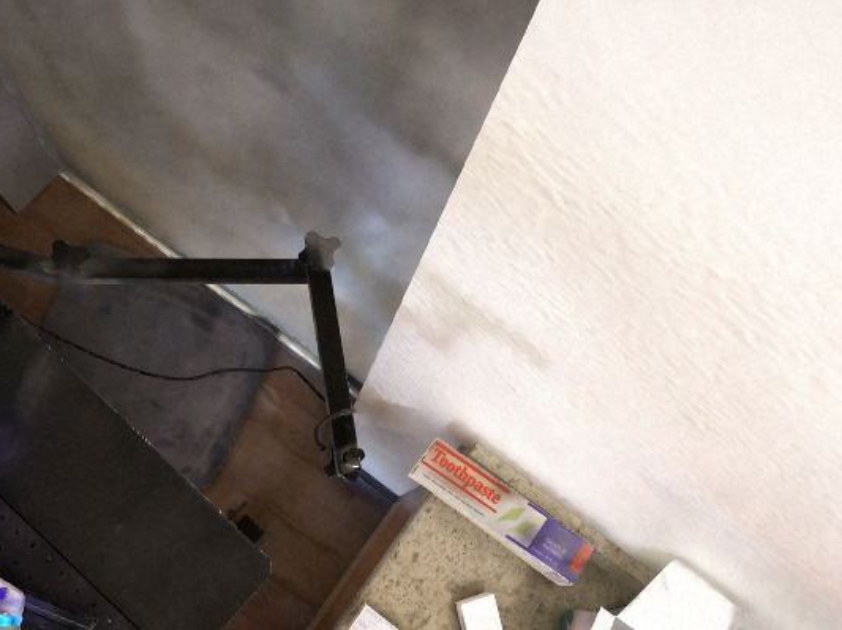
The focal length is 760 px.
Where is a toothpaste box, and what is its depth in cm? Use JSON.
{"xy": [520, 513], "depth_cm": 88.5}
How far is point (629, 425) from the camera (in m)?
0.62
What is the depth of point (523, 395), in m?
0.71
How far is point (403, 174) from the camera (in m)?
0.85
